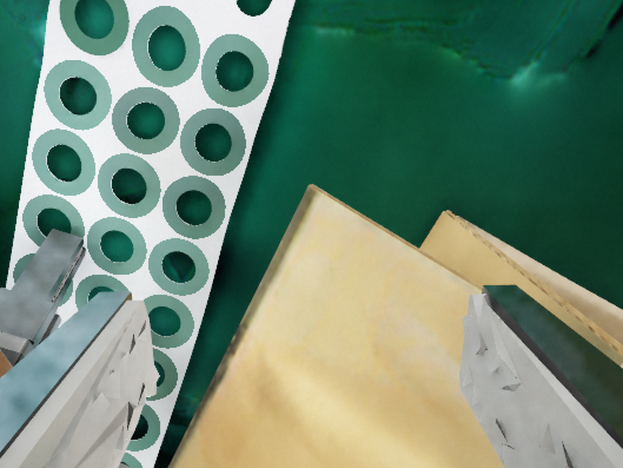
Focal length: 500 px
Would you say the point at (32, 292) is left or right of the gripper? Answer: Going by the photo, left.
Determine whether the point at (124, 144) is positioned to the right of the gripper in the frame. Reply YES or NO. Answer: NO
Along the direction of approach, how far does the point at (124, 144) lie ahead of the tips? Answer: Close to 18.6 centimetres.
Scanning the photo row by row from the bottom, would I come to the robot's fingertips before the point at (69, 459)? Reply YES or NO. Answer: NO.
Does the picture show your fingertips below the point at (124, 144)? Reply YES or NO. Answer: YES.
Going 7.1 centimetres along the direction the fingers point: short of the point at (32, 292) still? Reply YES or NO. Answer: YES
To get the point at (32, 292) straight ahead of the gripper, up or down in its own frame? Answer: You'd move down.
